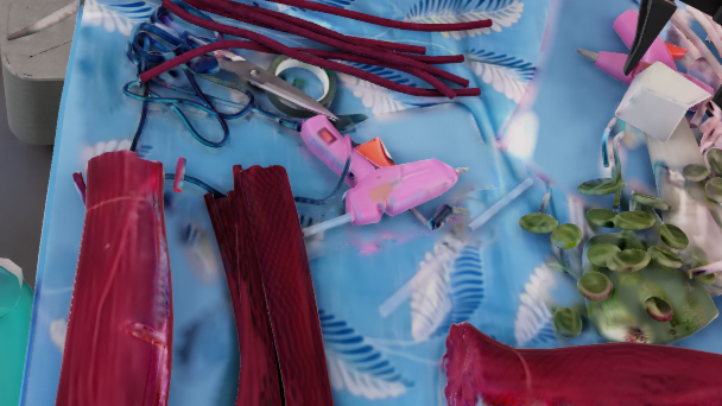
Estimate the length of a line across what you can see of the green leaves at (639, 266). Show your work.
Physical span ≈ 11.5 cm
Endpoints: (615, 211), (672, 343)
Span in the image = √((672 - 615)² + (343 - 211)²) = 144 px
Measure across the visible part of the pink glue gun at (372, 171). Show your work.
Physical span ≈ 6.6 cm
Endpoints: (361, 145), (392, 215)
Span in the image = √((392 - 361)² + (215 - 145)²) = 77 px
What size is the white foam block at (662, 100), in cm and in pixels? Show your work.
Physical span ≈ 5.8 cm
Endpoints: (643, 131), (680, 74)
Span in the image = √((680 - 643)² + (131 - 74)²) = 68 px
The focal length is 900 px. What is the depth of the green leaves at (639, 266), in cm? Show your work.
Depth = focal length · physical span / span in the image = 900 · 11.5 / 144 = 71.9 cm
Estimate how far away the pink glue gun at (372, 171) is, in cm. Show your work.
Depth = focal length · physical span / span in the image = 900 · 6.6 / 77 = 77.1 cm
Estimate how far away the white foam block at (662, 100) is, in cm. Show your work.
Depth = focal length · physical span / span in the image = 900 · 5.8 / 68 = 76.8 cm
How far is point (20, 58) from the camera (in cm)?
131.3
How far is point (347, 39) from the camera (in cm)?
81.0
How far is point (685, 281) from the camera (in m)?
0.743
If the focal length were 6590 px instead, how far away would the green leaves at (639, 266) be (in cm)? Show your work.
Depth = focal length · physical span / span in the image = 6590 · 11.5 / 144 = 526.3 cm
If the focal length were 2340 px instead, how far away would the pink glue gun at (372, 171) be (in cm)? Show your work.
Depth = focal length · physical span / span in the image = 2340 · 6.6 / 77 = 200.6 cm
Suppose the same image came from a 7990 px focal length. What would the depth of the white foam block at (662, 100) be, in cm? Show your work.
Depth = focal length · physical span / span in the image = 7990 · 5.8 / 68 = 681.5 cm
